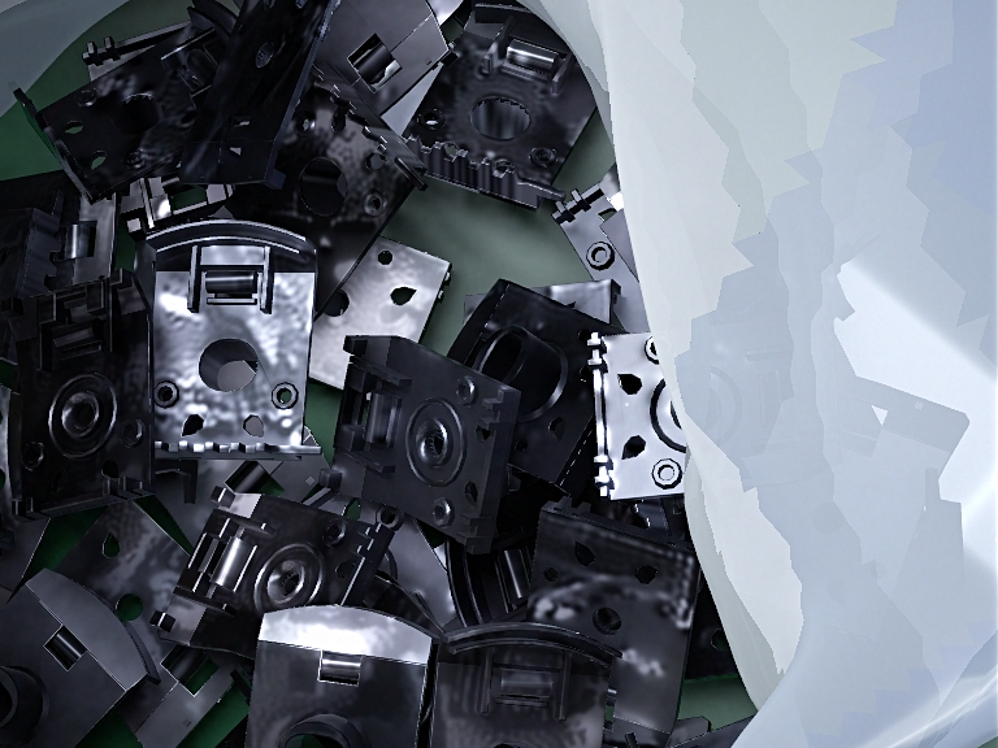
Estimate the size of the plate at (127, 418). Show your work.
Real size ≈ 5.3 cm
Opposite edges: (75, 284), (87, 508)
Apparent size = √((87 − 75)² + (508 − 284)²) = 224 px
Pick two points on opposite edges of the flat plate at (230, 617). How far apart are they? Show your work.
Real size ≈ 3.9 cm
Opposite edges: (250, 659), (292, 500)
Apparent size = √((292 − 250)² + (659 − 500)²) = 164 px
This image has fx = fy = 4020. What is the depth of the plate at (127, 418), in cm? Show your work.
Distance = focal length × real size / apparent size = 4020 × 5.3 / 224 = 95.1 cm
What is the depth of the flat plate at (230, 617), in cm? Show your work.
Distance = focal length × real size / apparent size = 4020 × 3.9 / 164 = 95.6 cm
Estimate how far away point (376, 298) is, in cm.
92.5
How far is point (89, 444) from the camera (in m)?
0.905
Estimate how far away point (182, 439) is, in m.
0.907
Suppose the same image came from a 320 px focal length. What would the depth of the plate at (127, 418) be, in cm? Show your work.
Distance = focal length × real size / apparent size = 320 × 5.3 / 224 = 7.6 cm
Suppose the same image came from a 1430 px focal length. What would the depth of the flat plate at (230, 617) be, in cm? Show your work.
Distance = focal length × real size / apparent size = 1430 × 3.9 / 164 = 34.0 cm
